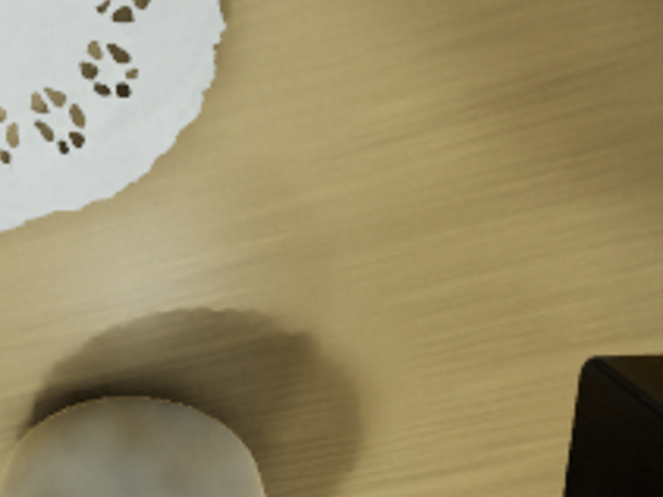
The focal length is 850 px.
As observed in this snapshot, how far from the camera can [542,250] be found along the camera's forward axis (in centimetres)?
22.6

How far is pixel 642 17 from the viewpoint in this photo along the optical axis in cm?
19.4

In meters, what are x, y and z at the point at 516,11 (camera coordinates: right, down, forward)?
(0.036, -0.049, 0.188)

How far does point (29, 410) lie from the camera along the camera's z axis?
23.0cm

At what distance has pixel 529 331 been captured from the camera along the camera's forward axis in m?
0.242

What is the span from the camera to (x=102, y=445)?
0.208 m

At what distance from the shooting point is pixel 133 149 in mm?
182

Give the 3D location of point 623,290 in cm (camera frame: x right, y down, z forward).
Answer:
(7.2, 1.1, 23.9)

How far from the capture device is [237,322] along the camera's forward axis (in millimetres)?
224

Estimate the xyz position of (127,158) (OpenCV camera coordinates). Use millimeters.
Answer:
(-46, -20, 183)

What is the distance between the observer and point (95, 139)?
0.593 ft

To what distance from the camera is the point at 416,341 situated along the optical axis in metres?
0.238
